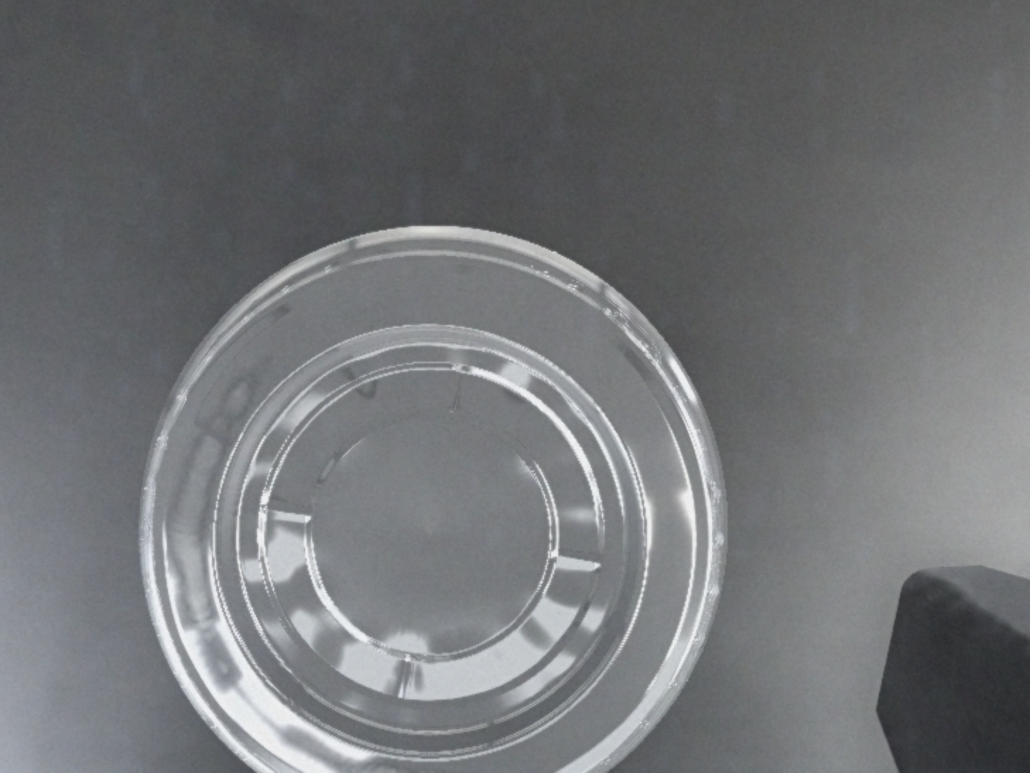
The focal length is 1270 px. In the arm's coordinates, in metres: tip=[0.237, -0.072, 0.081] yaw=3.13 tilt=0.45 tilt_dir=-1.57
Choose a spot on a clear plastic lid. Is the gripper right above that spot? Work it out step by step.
Clear plastic lid: at (435, 604)
Going straight down, the gripper lands at: (405, 641)
Offset right in the image ≈ 0.003 m
Offset up in the image ≈ 0.003 m
Image right, in the arm's axes = (cos(yaw), sin(yaw)) = (cos(3.13), sin(3.13)) = (-1.000, 0.012)
Image up, in the arm's axes = (-sin(yaw), cos(yaw)) = (-0.012, -1.000)
Move = offset right * image right + offset up * image up = 0.003 * (-1.000, 0.012) + 0.003 * (-0.012, -1.000) = (-0.003, -0.003) m
Target = tip + move = (0.237, -0.072) + (-0.003, -0.003) = (0.234, -0.075) m
Length of the move = sqrt((-0.003)^2 + (-0.003)^2) = 0.004 m
Lined up (within 0.02 m)? 0.004 < 0.02, so yes
